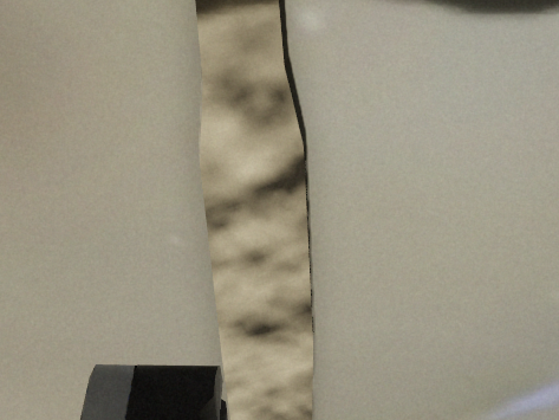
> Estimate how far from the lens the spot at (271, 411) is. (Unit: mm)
315
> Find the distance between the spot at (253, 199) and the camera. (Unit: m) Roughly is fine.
0.24
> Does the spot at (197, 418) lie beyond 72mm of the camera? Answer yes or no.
Yes
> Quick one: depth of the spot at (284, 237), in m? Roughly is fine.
0.25
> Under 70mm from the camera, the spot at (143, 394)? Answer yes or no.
No
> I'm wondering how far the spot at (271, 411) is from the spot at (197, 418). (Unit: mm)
215
